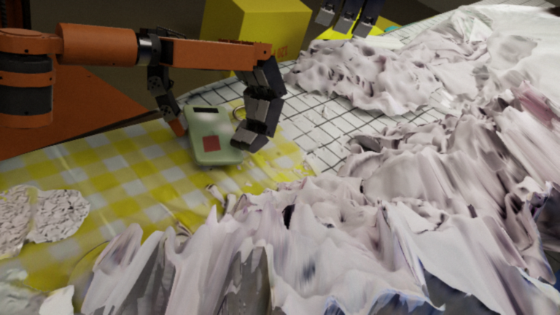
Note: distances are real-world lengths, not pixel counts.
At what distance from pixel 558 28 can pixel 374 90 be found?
2.229 feet

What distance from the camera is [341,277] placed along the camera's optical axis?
0.456 metres

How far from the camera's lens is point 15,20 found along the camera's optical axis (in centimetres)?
127.3

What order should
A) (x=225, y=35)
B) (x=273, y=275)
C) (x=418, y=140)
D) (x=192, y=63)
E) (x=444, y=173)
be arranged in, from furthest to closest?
1. (x=225, y=35)
2. (x=418, y=140)
3. (x=444, y=173)
4. (x=192, y=63)
5. (x=273, y=275)

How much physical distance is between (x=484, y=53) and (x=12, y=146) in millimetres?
1308

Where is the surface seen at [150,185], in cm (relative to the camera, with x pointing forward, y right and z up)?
(69.5, -19.0, -4.1)

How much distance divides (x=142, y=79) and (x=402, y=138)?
1631mm

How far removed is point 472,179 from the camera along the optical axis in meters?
0.665

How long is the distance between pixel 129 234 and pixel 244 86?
18.85 inches

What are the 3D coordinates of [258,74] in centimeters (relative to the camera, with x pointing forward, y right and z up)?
(70.8, -3.2, 12.4)

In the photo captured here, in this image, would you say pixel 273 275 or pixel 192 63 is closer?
pixel 273 275

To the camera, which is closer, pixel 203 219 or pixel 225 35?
pixel 203 219

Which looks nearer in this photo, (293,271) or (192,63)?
(293,271)

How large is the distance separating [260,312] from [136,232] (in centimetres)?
20.1

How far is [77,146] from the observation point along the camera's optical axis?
2.350ft

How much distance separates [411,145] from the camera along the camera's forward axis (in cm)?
77.7

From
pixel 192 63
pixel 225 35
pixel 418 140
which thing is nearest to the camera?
pixel 192 63

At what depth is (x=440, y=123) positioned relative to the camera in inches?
34.31

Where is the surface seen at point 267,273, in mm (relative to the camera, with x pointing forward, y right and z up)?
(451, -11, -110)

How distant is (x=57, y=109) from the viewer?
1.405 meters

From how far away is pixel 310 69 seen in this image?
3.320 feet

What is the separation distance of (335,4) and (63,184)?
1.839 ft

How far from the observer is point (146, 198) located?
674 millimetres
